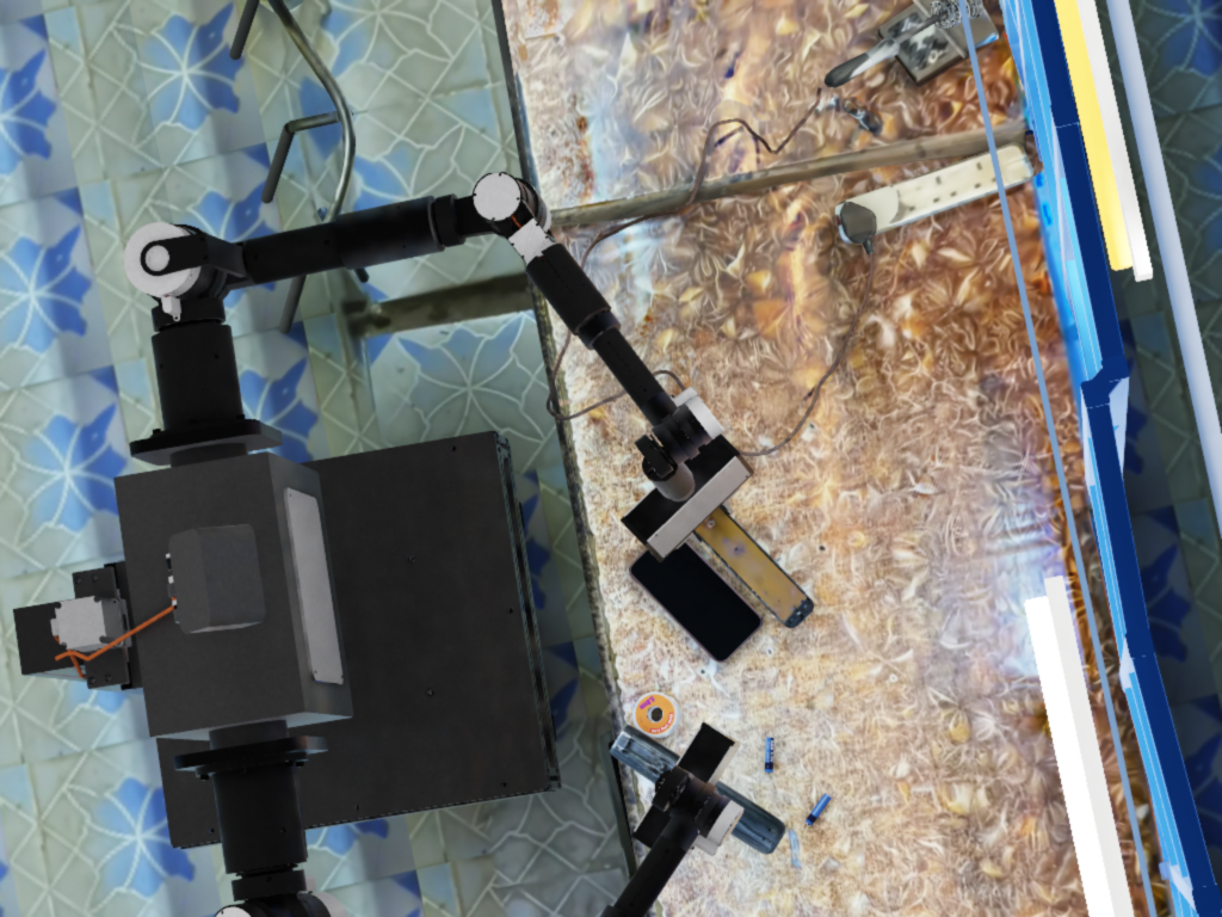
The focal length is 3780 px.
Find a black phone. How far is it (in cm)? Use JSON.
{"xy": [684, 592], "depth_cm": 452.4}
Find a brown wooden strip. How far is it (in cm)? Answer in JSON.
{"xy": [905, 158], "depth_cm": 453.1}
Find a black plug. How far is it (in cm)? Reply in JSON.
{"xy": [856, 225], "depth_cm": 449.9}
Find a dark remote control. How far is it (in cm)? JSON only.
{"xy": [642, 749], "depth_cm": 446.1}
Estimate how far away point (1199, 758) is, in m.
5.458
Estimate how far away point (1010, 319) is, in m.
4.516
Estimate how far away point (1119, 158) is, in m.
4.051
